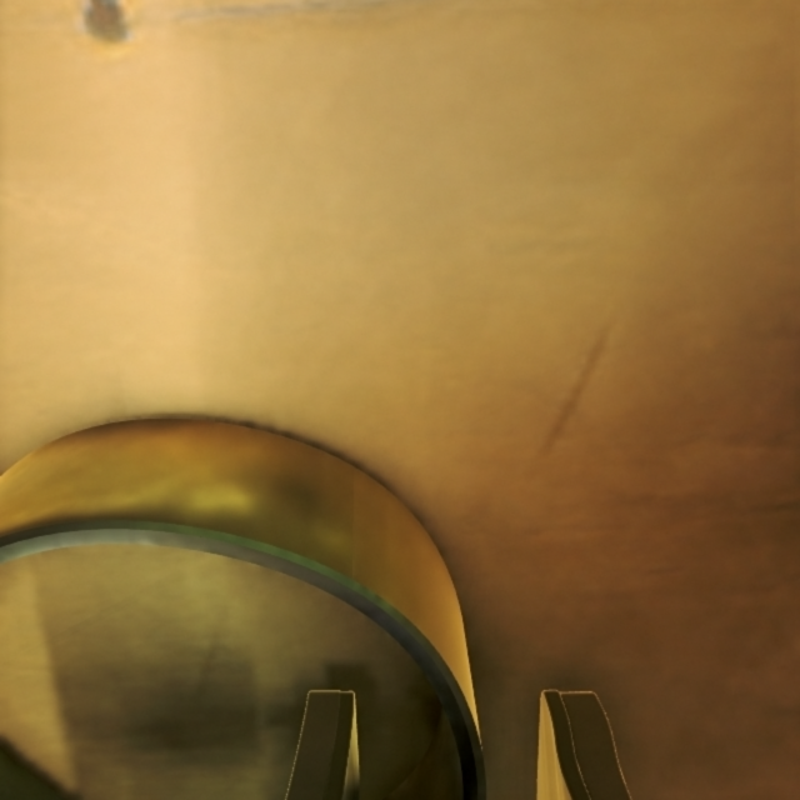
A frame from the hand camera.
Compared with the fingertips, the spot at x=389, y=723 sits off to the side by 9 mm left.
With respect to the gripper tips, the lateral displacement of the spot at x=381, y=735 is 10 mm left.
From the viewpoint of this photo, the spot at x=583, y=584 is 142 mm away.
Relative to where the gripper currently aims, the spot at x=583, y=584 lies 20 mm right and 22 mm up.
